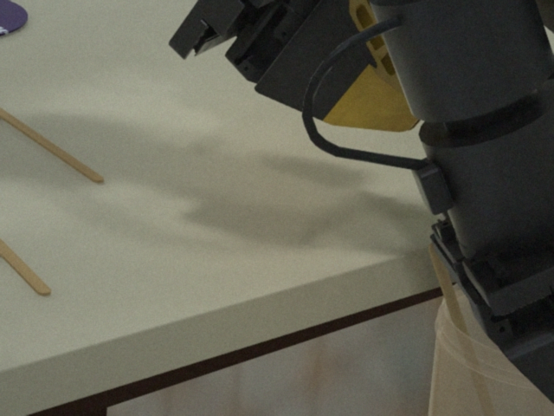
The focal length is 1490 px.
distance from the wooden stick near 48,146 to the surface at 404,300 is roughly 19.6 cm
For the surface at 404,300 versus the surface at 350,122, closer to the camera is the surface at 350,122.
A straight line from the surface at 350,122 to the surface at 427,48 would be 12.3 cm long.
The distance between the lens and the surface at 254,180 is 72.2 cm.
